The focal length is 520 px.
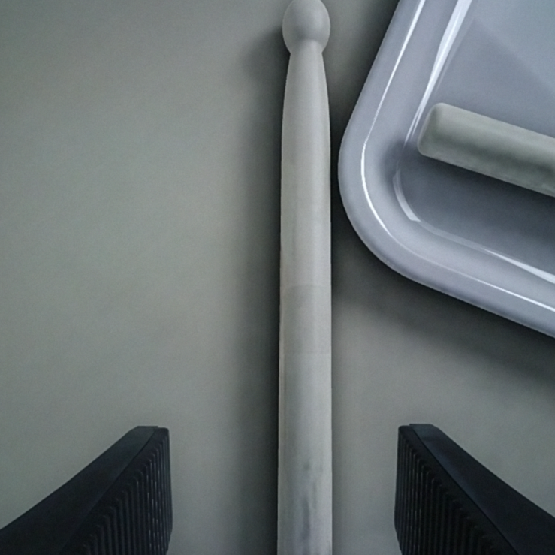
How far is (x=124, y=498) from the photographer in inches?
2.87

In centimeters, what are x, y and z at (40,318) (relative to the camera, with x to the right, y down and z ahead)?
(-6.9, 1.2, 15.0)

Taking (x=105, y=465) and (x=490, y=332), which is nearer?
(x=105, y=465)

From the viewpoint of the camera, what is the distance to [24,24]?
0.541ft

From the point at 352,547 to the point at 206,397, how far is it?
57 mm

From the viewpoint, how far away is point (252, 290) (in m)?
0.15

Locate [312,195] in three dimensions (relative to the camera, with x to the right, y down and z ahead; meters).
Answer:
(0.010, -0.022, 0.142)

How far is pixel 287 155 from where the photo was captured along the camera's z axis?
146 mm

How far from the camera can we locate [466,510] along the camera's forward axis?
67 millimetres

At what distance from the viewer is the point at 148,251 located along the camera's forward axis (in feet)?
0.50

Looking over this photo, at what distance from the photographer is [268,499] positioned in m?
0.14

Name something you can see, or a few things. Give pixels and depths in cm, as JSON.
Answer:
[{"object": "wooden drumstick", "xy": [497, 140], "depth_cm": 13.8}]

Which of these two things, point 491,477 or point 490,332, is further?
point 490,332

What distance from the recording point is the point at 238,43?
16.4 cm

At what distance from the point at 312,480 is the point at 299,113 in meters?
0.10

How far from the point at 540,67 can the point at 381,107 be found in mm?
56

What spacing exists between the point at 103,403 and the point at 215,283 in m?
0.05
